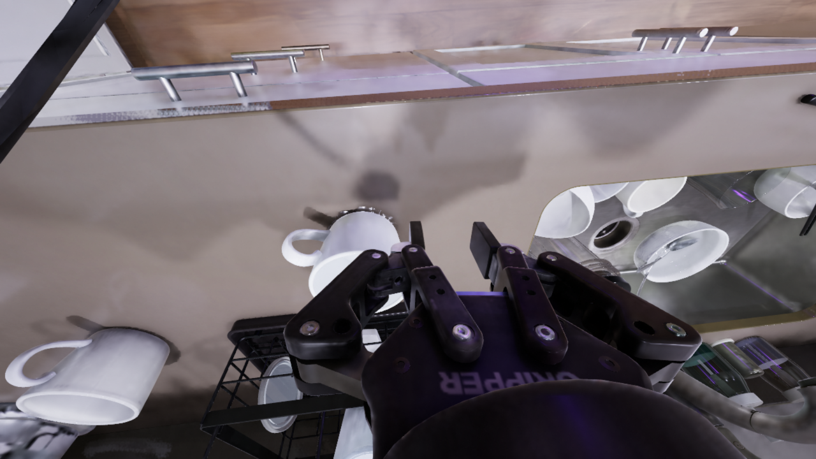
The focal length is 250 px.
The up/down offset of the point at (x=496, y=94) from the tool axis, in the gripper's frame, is 9.0cm up.
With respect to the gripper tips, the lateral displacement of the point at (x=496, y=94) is 4.8cm to the right.
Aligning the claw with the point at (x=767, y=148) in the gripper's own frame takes 34.7cm to the right and 4.3cm up.
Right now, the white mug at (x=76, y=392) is 43.0cm from the gripper tips.
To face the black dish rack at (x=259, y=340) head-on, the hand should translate 25.0cm to the left and 23.7cm down.
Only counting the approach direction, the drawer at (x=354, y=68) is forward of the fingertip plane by 40.4cm.
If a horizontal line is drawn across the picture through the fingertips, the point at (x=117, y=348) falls below it.
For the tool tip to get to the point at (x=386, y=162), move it 4.4cm to the left, 3.6cm up and 7.7cm forward.
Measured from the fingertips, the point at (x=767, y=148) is 36.6cm away.
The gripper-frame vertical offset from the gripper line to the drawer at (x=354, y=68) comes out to 15.1cm up.
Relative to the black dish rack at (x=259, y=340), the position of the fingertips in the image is higher.
